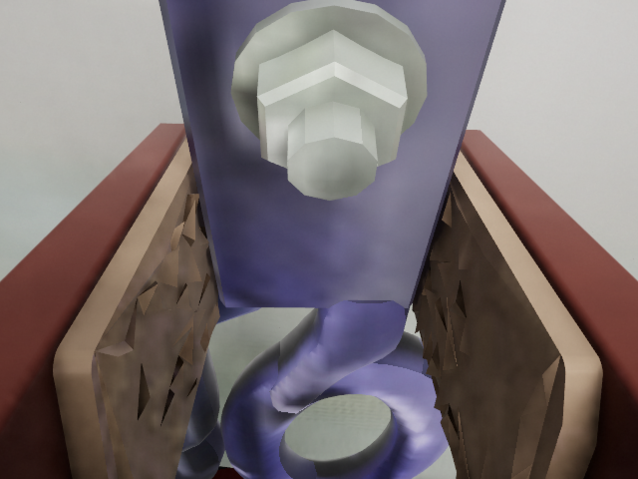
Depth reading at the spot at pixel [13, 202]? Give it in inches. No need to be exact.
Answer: Estimated at 6 inches.
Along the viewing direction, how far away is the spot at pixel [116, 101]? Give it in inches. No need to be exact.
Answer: About 5 inches from the camera.
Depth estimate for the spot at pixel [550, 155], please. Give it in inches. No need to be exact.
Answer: Its depth is about 5 inches.
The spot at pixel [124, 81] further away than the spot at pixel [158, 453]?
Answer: yes
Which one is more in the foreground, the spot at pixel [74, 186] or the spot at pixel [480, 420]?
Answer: The spot at pixel [480, 420], by the look of it.
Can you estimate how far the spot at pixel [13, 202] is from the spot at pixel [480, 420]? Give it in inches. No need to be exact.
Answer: Estimated: 6 inches.
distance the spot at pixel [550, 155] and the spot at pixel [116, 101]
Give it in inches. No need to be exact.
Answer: About 4 inches apart.
